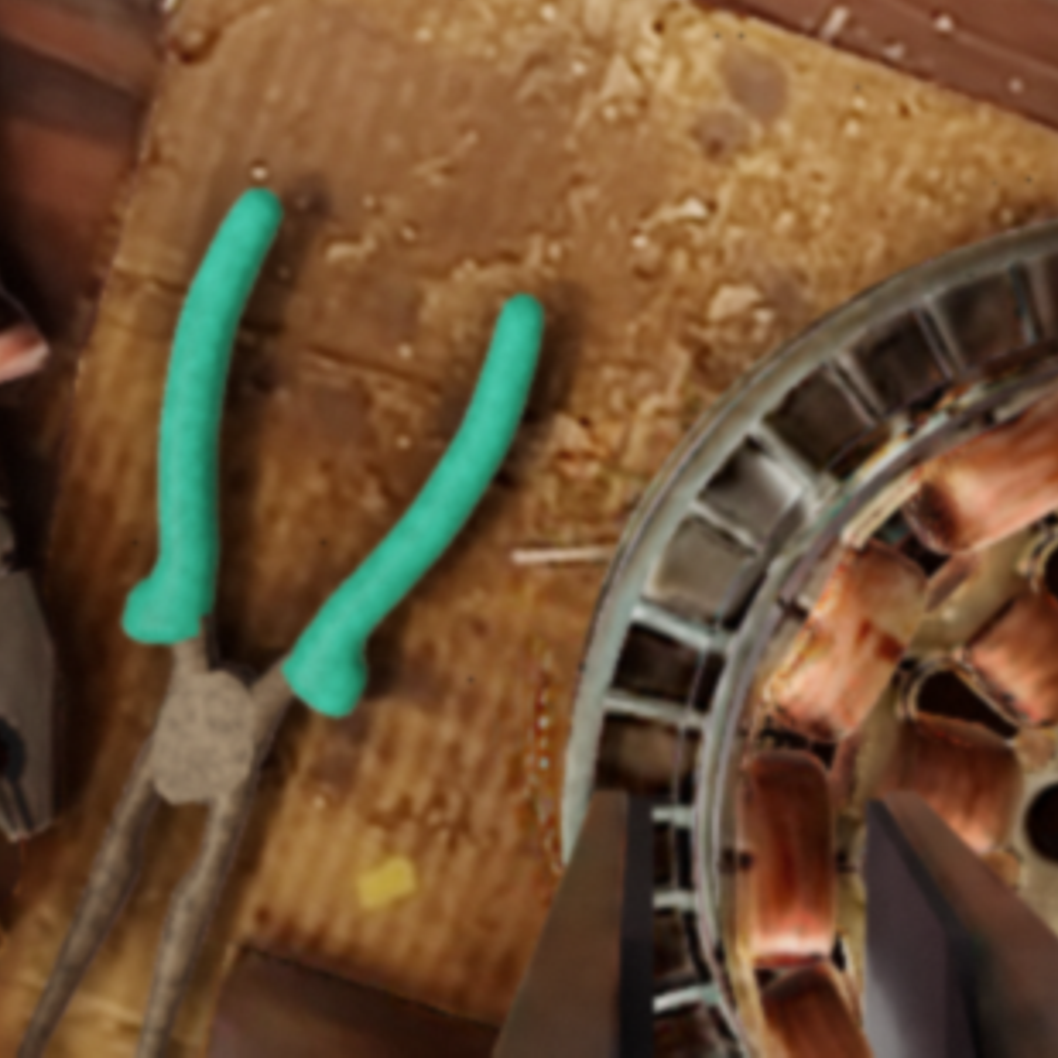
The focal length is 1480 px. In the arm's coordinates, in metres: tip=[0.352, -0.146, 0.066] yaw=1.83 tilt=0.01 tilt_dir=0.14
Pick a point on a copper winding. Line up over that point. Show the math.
Copper winding: pixel (778, 854)
Where the gripper would land: (749, 883)
Error right in the image ≈ 0.004 m
Error up in the image ≈ 0.004 m
Image right, in the arm's axes = (cos(yaw), sin(yaw)) = (cos(1.83), sin(1.83)) = (-0.256, 0.967)
Image up, in the arm's axes = (-sin(yaw), cos(yaw)) = (-0.967, -0.256)
Move = error right × image right + error up × image up = 0.004 × (-0.256, 0.967) + 0.004 × (-0.967, -0.256) = (-0.005, 0.003) m
New position = tip + move = (0.352, -0.146) + (-0.005, 0.003) = (0.347, -0.143) m
Distance to move = √((-0.005)² + 0.003²) = 0.006 m
Lined up already (within 0.02 m)? 0.006 < 0.02, so yes
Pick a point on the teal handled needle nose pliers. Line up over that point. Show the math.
Teal handled needle nose pliers: pixel (193, 727)
Where the gripper would land: (749, 883)
Error right in the image ≈ -0.091 m
Error up in the image ≈ 0.008 m
Image right, in the arm's axes = (cos(yaw), sin(yaw)) = (cos(1.83), sin(1.83)) = (-0.256, 0.967)
Image up, in the arm's axes = (-sin(yaw), cos(yaw)) = (-0.967, -0.256)
Move = error right × image right + error up × image up = -0.091 × (-0.256, 0.967) + 0.008 × (-0.967, -0.256) = (0.016, -0.090) m
New position = tip + move = (0.352, -0.146) + (0.016, -0.090) = (0.368, -0.236) m
Distance to move = √(0.016² + (-0.090)²) = 0.091 m
Lined up already (within 0.02 m)? 0.091 ≥ 0.02, so no
